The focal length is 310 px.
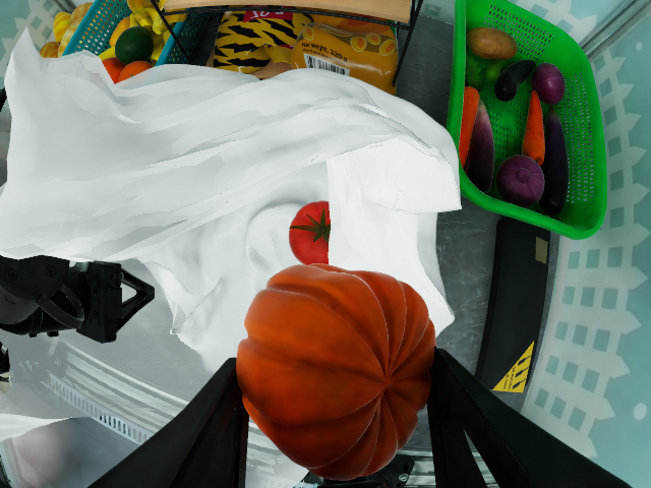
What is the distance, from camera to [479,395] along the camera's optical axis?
0.213 feet

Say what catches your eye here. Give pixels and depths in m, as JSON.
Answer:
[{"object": "dark green round fruit", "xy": [136, 40], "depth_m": 0.330}, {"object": "dark vegetable", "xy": [510, 84], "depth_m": 0.363}, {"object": "purple onion", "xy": [554, 82], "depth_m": 0.344}, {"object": "black wire shelf", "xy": [380, 6], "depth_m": 0.241}]

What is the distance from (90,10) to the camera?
0.32m

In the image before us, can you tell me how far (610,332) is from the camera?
0.907 ft

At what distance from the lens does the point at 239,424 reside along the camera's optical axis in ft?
0.28

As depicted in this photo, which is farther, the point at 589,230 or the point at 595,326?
the point at 595,326

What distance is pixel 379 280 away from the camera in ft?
0.28

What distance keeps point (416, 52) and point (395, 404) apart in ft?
1.66

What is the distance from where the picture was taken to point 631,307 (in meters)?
0.25

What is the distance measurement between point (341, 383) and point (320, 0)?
33.1 cm

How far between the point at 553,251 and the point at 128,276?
0.57 metres

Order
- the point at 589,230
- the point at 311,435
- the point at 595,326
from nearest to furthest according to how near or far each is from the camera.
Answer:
the point at 311,435 < the point at 589,230 < the point at 595,326

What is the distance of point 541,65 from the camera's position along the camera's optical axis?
35.4 cm

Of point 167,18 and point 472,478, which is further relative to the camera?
point 167,18

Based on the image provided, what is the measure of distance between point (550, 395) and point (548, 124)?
0.44m

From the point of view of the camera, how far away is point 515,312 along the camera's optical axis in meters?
0.36

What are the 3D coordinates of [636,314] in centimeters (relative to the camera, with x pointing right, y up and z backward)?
(39.7, -9.0, -23.7)

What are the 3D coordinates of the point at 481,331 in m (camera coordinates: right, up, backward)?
(0.221, -0.124, -0.382)
